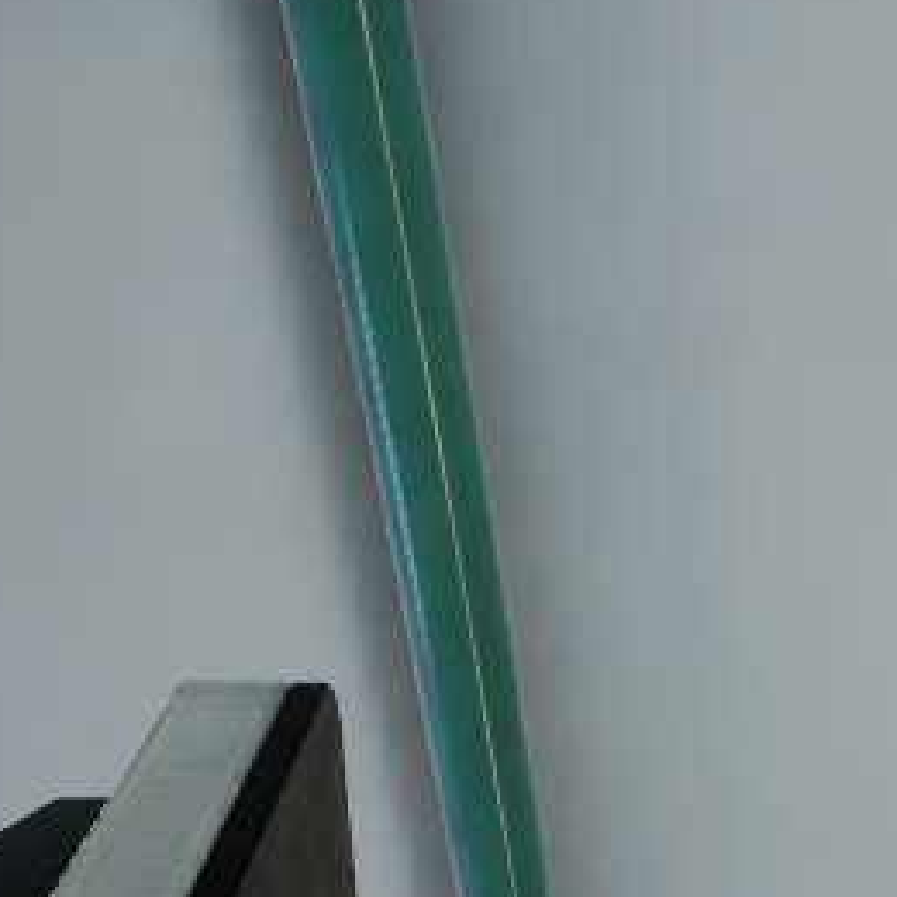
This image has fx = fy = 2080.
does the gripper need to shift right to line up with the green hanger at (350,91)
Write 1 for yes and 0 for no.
0
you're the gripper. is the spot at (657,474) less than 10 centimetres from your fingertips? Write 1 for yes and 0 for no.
1
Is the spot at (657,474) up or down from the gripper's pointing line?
down
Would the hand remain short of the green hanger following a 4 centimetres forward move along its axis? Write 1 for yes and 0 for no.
1
